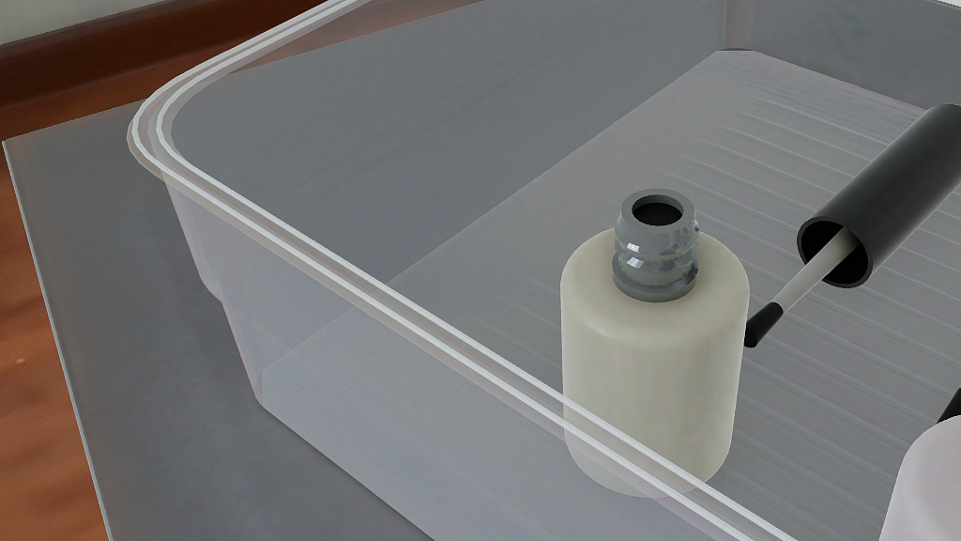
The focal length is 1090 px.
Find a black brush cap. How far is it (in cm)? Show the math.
Position in the image: (892, 211)
Endpoints: (827, 201), (886, 260)
Apparent size = sqrt((886 - 827)^2 + (260 - 201)^2) = 83 px
Actual size ≈ 1.6 cm
Depth = focal length * actual size / apparent size = 1090 * 1.6 / 83 = 21.0 cm
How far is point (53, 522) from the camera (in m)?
1.11
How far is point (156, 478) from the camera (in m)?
0.20
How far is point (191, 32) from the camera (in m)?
1.81
